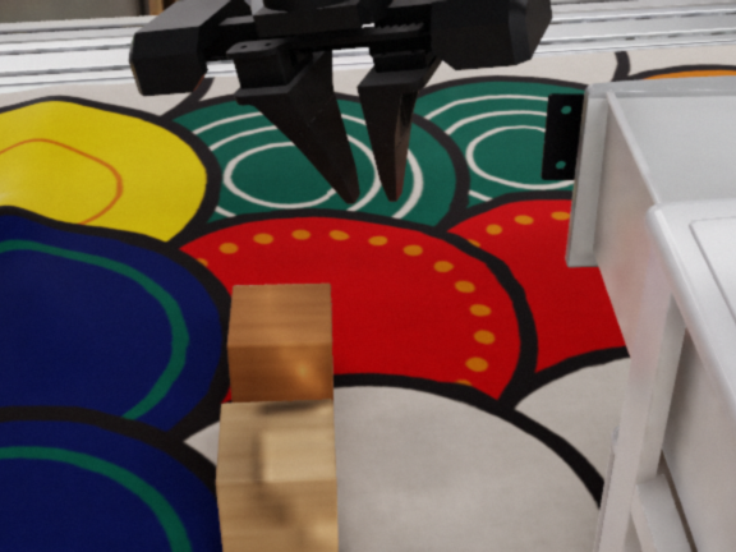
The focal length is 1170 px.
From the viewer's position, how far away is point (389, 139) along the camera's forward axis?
52.6 centimetres

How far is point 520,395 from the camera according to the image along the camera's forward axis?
603 mm

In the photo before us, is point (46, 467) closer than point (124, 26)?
Yes

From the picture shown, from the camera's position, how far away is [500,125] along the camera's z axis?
2.771ft

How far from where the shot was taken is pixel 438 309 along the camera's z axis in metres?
0.664

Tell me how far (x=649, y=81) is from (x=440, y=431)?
0.665ft

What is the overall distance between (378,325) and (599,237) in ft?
0.594

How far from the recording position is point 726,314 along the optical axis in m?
0.334

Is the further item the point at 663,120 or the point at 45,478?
the point at 45,478

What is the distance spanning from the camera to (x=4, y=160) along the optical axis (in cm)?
79.6

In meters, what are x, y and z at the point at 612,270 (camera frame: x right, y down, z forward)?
(0.102, -0.002, 0.482)

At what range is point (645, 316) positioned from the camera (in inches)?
15.27

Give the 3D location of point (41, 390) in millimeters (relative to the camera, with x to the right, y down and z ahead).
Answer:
(-168, 59, 609)

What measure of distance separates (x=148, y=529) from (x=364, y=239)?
10.06 inches

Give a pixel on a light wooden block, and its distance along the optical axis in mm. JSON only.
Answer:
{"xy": [257, 500], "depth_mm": 491}

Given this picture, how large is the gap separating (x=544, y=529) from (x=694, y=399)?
6.80 inches

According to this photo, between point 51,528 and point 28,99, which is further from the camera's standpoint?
point 28,99

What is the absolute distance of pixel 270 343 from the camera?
55.9 cm
